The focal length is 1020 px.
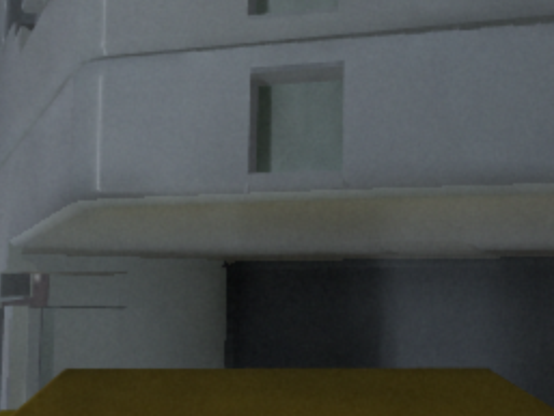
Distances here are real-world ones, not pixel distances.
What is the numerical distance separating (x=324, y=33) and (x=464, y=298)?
7.7 cm

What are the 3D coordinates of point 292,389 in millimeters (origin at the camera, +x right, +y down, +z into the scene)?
(1, 14, 81)

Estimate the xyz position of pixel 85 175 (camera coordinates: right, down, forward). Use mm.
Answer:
(-14, -2, 72)

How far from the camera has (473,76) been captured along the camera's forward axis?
6.5cm

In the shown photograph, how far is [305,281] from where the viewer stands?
14.6 centimetres

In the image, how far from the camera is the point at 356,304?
14.3 centimetres

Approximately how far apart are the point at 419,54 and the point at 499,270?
0.077m

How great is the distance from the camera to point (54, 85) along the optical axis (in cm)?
8.5

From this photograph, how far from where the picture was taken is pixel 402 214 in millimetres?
79

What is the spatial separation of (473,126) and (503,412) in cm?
2.1

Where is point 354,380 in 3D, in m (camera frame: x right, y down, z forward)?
(0.006, 0.014, 0.085)

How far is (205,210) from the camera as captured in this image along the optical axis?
74mm

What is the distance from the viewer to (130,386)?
0.268 ft

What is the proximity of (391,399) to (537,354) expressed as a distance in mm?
64

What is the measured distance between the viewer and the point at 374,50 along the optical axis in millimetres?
67

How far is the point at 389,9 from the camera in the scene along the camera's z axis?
2.66 inches
